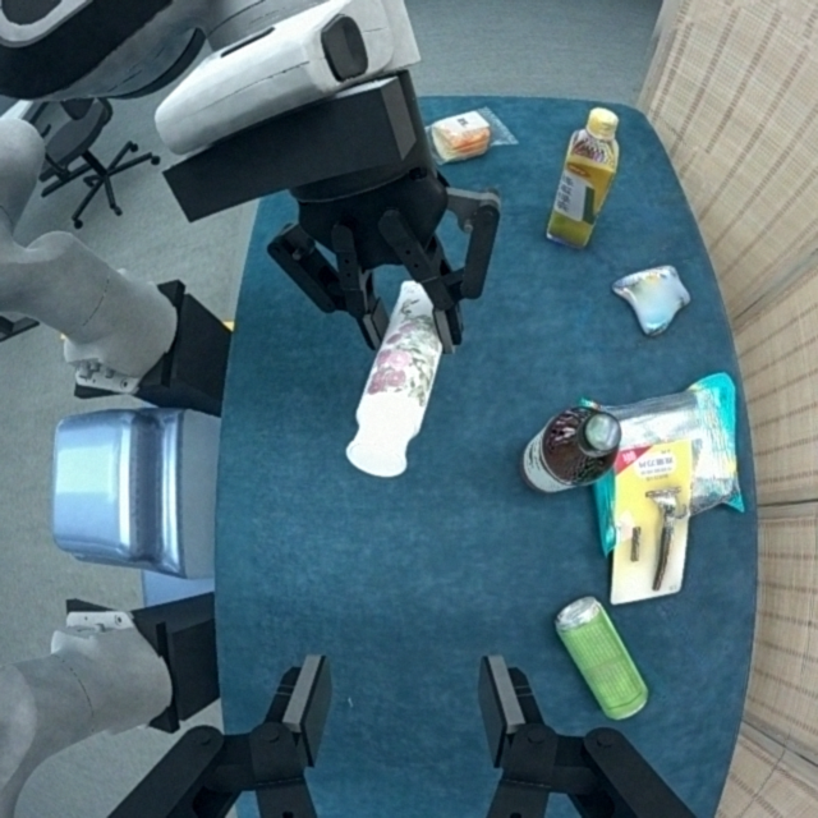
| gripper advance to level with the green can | 8.1 inches |
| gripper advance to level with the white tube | 3.9 inches |
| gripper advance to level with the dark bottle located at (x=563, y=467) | 7.3 inches |
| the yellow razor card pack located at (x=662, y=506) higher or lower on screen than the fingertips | higher |
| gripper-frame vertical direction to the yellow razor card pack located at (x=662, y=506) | down |
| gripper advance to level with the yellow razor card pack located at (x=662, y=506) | 9.9 inches |
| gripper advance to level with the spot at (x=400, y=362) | 4.7 inches |
